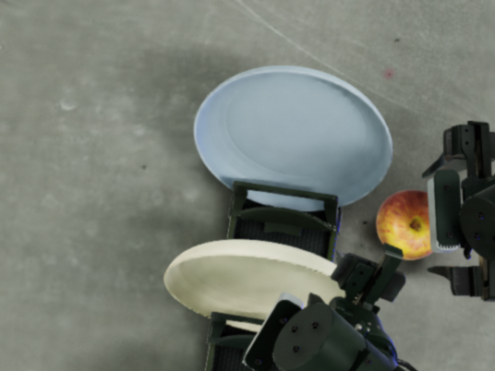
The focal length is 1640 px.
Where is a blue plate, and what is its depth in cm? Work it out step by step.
Pixel: (282, 134)
Edge pixels: (195, 117), (392, 148)
Size in pixels = √((392 - 195)² + (148 - 117)²) = 199 px
Actual size ≈ 19.5 cm
Depth = focal length · actual size / size in pixels = 1640 · 19.5 / 199 = 160.7 cm
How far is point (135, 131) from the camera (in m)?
1.720
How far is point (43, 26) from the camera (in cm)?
174.6
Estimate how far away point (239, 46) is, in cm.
172.1
